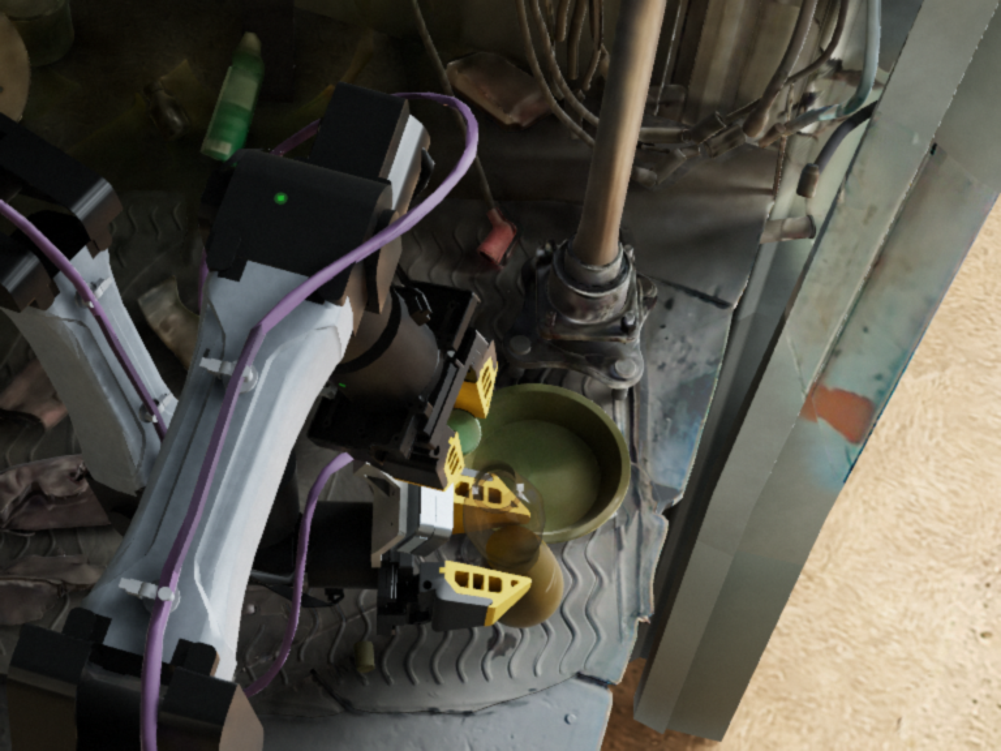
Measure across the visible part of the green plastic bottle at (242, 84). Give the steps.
Real size: about 10.8 cm
Endpoints: (218, 160), (258, 39)
Apparent size = sqrt((258 - 218)^2 + (160 - 39)^2) = 127 px
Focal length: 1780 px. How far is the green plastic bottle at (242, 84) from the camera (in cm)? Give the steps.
Distance from the camera = focal length * real size / apparent size = 1780 * 10.8 / 127 = 151.4 cm
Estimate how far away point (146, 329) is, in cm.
136.4
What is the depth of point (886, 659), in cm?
243.7
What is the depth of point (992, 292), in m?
2.789
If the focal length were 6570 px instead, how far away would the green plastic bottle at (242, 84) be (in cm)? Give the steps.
Distance from the camera = focal length * real size / apparent size = 6570 * 10.8 / 127 = 558.7 cm
